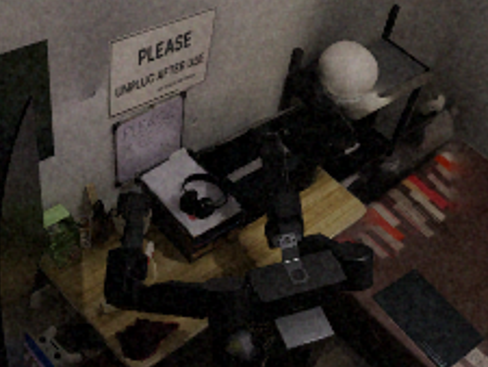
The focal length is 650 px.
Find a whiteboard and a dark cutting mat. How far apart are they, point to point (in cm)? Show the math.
Whiteboard: pixel (131, 146), depth ≈ 228.0 cm
Dark cutting mat: pixel (443, 324), depth ≈ 287.2 cm
Difference across the image ≈ 142.2 cm
Depth difference = 287.2 − 228.0 = 59.2 cm
Distance = √(difference across the image² + depth difference²) = √(142.2² + 59.2²) = 154.0 cm
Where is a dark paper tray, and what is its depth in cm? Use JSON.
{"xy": [183, 244], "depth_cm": 234.0}
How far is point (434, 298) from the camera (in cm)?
295.1
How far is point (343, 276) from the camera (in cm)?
180.6
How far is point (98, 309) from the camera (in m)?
2.21
